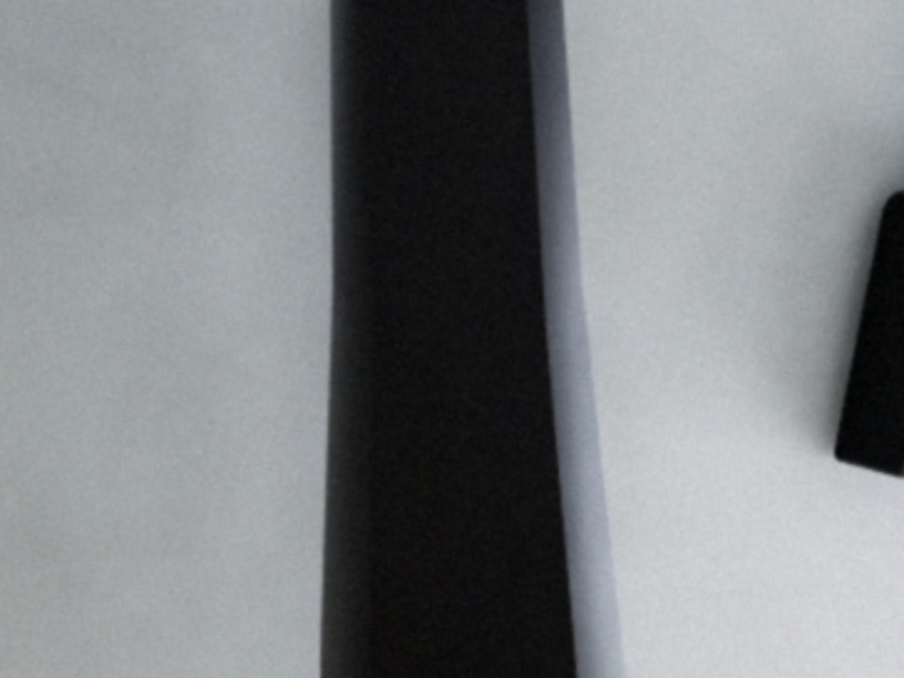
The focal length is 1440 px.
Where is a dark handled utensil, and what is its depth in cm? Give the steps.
Location: (460, 517)
Endpoints: (330, 322), (585, 312)
Apparent size = √((585 - 330)² + (322 - 312)²) = 255 px
Physical size ≈ 1.2 cm
Distance = focal length · physical size / apparent size = 1440 · 1.2 / 255 = 6.8 cm
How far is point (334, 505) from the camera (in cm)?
6.8
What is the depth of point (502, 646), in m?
0.067
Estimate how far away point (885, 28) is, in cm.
12.1
